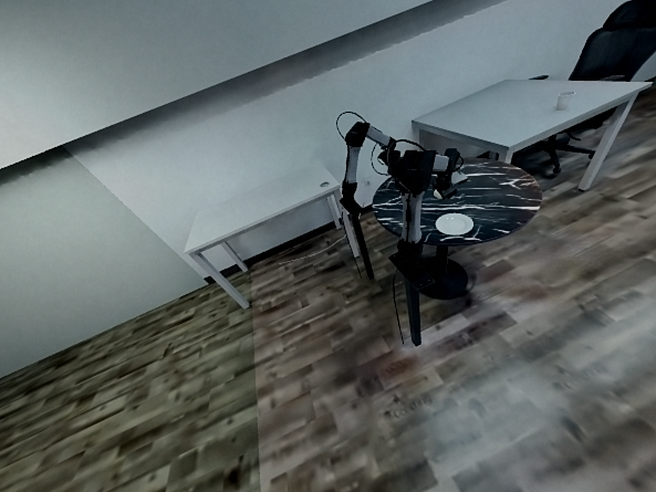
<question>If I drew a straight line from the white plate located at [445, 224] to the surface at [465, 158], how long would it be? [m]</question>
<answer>Roughly 0.66 m.</answer>
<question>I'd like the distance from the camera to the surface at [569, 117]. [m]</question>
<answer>Roughly 1.30 m.</answer>
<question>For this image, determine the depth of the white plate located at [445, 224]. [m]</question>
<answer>Roughly 1.04 m.</answer>
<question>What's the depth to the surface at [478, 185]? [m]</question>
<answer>Roughly 1.18 m.</answer>
